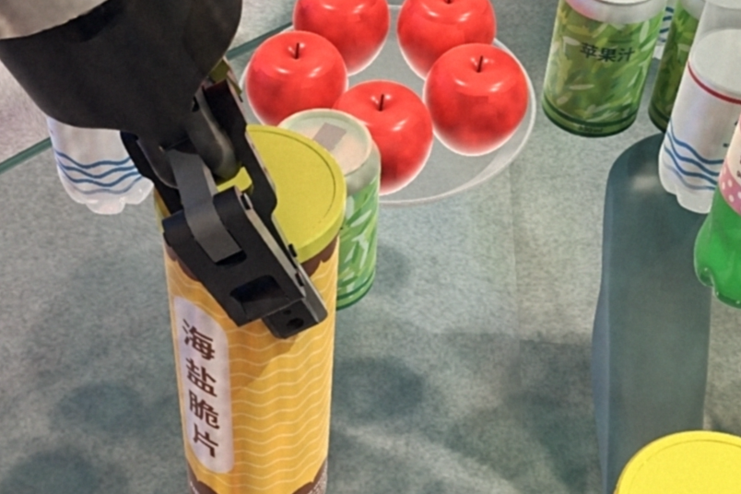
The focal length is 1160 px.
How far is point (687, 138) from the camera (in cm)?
70.9
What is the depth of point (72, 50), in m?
0.318
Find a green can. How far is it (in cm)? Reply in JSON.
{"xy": [617, 2], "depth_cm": 71.5}
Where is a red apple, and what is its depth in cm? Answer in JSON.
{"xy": [470, 121], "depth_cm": 73.9}
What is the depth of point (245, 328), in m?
0.433
